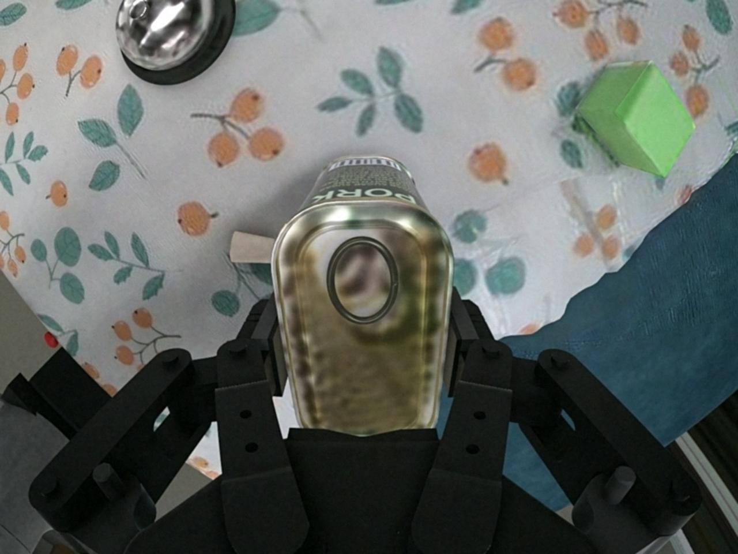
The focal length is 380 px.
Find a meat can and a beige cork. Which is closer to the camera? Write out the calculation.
Meat can: pixel (343, 239), depth ~ 10.4 cm
Beige cork: pixel (248, 250), depth ~ 23.2 cm
Compare the depths: 10.4 < 23.2
Answer: meat can
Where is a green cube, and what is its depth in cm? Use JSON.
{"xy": [610, 104], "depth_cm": 17.3}
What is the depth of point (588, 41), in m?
0.190
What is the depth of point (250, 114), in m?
0.214
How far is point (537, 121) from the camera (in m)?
0.215
